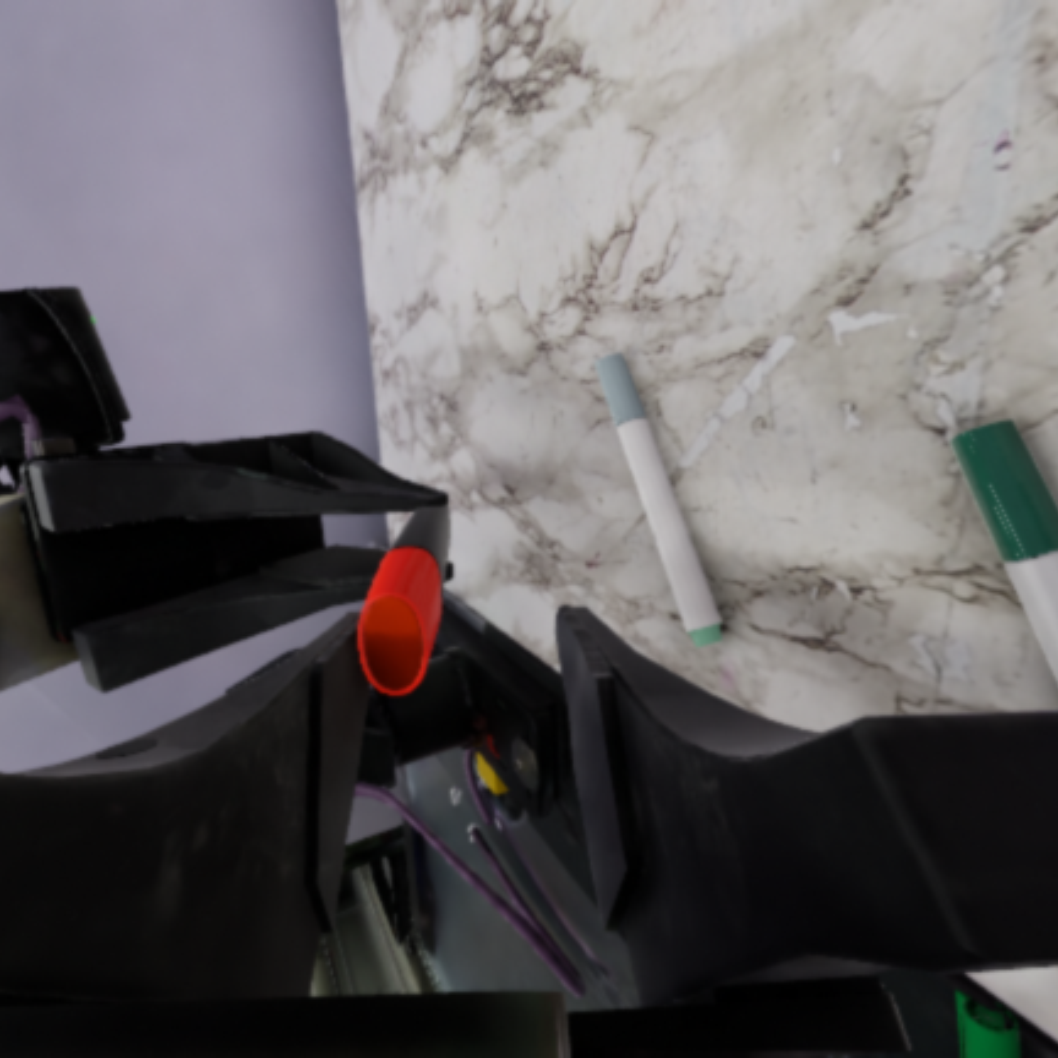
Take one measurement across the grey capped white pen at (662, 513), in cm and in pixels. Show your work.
Physical size ~ 9.2 cm
Edges: (628, 421), (710, 643)
Apparent size = sqrt((710 - 628)**2 + (643 - 421)**2) = 237 px
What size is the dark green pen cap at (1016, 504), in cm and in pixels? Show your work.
Physical size ~ 3.0 cm
Edges: (981, 426), (1039, 555)
Apparent size = sqrt((1039 - 981)**2 + (555 - 426)**2) = 141 px
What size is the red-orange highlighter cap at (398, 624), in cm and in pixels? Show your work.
Physical size ~ 3.8 cm
Edges: (379, 690), (420, 548)
Apparent size = sqrt((420 - 379)**2 + (690 - 548)**2) = 148 px
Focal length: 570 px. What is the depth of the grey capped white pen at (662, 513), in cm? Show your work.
Depth = focal length * physical size / apparent size = 570 * 9.2 / 237 = 22.1 cm
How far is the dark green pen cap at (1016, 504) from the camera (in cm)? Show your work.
Depth = focal length * physical size / apparent size = 570 * 3.0 / 141 = 12.1 cm
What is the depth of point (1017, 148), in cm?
12.3
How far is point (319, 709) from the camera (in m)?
0.104
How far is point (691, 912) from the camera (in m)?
0.068
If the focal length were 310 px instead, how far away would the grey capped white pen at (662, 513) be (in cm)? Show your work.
Depth = focal length * physical size / apparent size = 310 * 9.2 / 237 = 12.0 cm
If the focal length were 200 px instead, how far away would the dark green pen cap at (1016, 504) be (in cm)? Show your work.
Depth = focal length * physical size / apparent size = 200 * 3.0 / 141 = 4.3 cm
